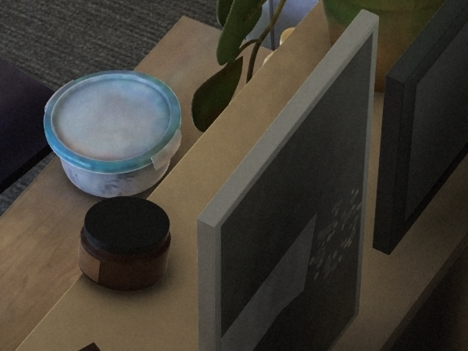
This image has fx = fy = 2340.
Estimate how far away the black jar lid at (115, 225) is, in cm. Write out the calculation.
Real size ~ 6.8 cm
Opposite edges: (83, 225), (169, 225)
Size in the image = 169 - 83 = 86 px
Depth = focal length * real size / size in the image = 2340 * 6.8 / 86 = 185.0 cm
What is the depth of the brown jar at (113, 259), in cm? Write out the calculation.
Real size ~ 7.4 cm
Opposite edges: (77, 257), (167, 262)
Size in the image = sqrt((167 - 77)**2 + (262 - 257)**2) = 90 px
Depth = focal length * real size / size in the image = 2340 * 7.4 / 90 = 192.4 cm
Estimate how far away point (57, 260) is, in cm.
288.2
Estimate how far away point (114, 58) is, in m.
4.213
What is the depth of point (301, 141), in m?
1.547
